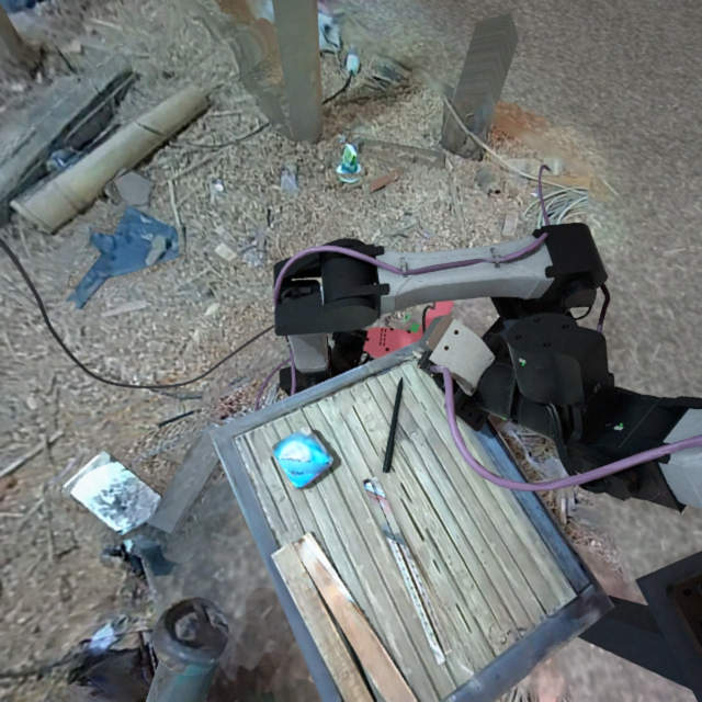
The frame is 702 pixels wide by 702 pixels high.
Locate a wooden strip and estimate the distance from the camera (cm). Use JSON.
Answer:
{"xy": [307, 551], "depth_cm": 46.6}

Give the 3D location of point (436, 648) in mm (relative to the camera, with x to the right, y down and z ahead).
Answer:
(94, 328, 439)

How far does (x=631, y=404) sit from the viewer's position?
33.8cm

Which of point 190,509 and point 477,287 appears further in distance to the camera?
point 190,509

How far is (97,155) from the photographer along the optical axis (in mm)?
1010

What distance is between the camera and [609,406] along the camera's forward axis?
35.2cm

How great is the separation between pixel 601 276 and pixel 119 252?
102.9 cm

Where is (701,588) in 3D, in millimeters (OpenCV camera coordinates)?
(383, 260, 436)

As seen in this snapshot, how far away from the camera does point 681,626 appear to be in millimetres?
453

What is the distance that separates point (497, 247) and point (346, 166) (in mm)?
763

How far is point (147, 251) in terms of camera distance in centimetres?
100.1

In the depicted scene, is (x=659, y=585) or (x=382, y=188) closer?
(x=659, y=585)

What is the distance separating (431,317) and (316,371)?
390mm

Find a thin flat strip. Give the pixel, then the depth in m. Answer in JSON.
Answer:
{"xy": [386, 508], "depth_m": 0.494}

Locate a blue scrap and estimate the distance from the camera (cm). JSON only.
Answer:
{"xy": [145, 248], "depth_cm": 100.3}

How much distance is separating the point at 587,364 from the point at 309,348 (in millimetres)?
369

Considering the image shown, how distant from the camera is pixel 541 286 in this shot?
455 mm

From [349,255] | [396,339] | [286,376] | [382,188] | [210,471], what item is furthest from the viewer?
[382,188]

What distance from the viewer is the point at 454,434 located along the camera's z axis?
0.983ft

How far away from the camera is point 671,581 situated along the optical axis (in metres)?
0.471

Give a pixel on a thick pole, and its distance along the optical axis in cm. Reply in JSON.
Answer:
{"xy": [47, 203], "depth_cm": 96.3}
